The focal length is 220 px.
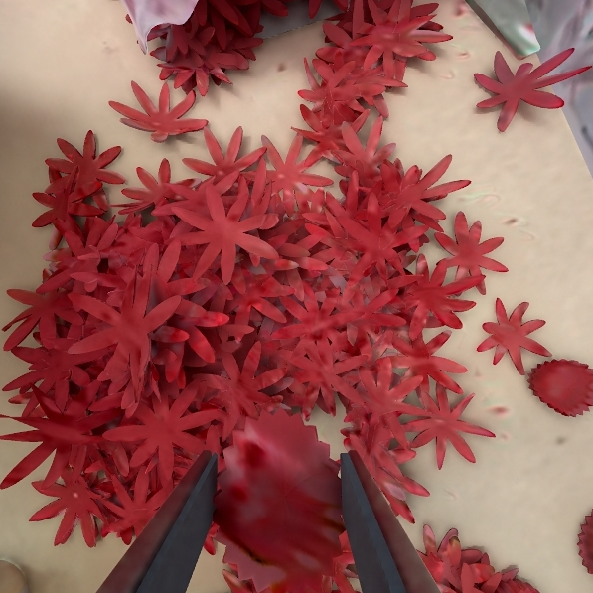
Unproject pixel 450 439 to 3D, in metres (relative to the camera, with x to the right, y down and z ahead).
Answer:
(0.112, 0.106, 0.162)

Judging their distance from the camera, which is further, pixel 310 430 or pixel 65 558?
pixel 65 558

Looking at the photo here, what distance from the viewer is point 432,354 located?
167 mm

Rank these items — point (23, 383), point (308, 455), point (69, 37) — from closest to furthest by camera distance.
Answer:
point (308, 455)
point (23, 383)
point (69, 37)

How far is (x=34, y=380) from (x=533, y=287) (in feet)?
1.183

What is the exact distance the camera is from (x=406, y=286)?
16.5cm

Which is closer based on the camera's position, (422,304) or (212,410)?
(212,410)

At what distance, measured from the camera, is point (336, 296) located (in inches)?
6.16

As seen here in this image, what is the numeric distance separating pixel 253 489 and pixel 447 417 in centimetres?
15.3

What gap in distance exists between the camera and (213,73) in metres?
0.161

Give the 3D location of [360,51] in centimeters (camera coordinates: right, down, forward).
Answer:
(4.8, -19.0, 17.3)

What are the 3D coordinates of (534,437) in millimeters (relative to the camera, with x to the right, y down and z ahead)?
(178, 106, 167)

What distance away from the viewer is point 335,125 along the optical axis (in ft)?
0.556

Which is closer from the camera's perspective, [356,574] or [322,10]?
[356,574]

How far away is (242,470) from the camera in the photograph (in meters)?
0.078

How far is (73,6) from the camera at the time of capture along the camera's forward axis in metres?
0.166

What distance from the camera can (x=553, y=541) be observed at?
0.164m

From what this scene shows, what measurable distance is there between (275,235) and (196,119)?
4.44 inches

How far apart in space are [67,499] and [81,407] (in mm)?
89

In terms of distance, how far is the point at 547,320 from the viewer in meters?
0.172

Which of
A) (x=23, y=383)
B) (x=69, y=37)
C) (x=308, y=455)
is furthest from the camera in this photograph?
(x=69, y=37)

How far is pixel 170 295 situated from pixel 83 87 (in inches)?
7.58

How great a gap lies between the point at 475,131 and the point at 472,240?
0.088 meters
